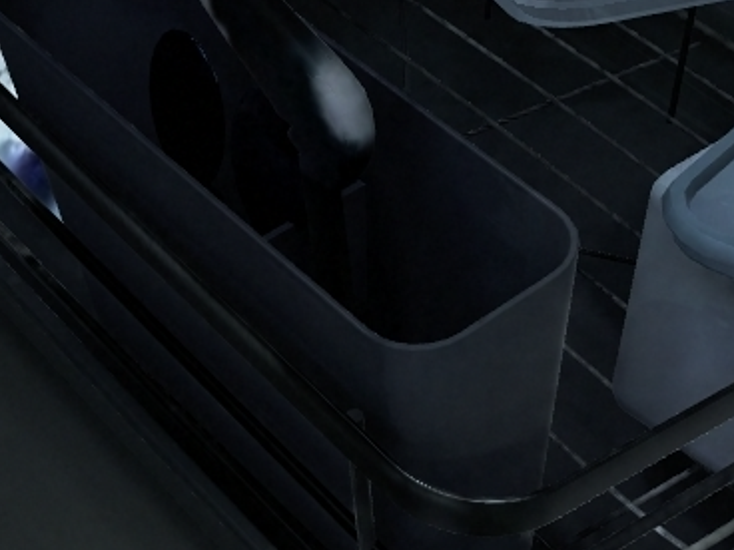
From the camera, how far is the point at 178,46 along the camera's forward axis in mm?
425

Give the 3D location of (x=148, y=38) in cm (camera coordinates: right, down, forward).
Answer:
(-5.8, -6.3, 47.8)

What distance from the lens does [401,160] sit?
0.412m

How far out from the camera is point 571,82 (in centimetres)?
67.1

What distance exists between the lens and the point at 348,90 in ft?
1.219

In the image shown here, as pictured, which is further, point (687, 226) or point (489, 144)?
point (489, 144)

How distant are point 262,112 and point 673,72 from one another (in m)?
0.303

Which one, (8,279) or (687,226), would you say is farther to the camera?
(8,279)

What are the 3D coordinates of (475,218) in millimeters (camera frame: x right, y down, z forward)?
(24, -13, 397)

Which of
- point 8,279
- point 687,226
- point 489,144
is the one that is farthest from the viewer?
point 489,144

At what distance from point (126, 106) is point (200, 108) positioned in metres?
0.065

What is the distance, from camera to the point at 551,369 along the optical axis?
0.381 meters

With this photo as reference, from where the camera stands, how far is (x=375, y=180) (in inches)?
16.79

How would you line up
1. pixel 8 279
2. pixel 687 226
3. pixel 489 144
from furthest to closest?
pixel 489 144
pixel 8 279
pixel 687 226

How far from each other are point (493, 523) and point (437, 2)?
0.395 m

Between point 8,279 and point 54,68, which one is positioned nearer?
point 54,68

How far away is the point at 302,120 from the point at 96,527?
0.567 ft

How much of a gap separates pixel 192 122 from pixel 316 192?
0.164 feet

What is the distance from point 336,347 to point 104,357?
0.184m

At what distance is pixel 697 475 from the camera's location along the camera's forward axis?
0.511 metres

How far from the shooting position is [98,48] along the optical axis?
1.548 ft

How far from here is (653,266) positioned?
452 millimetres

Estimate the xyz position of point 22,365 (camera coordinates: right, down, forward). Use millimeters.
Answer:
(-105, 28, 555)
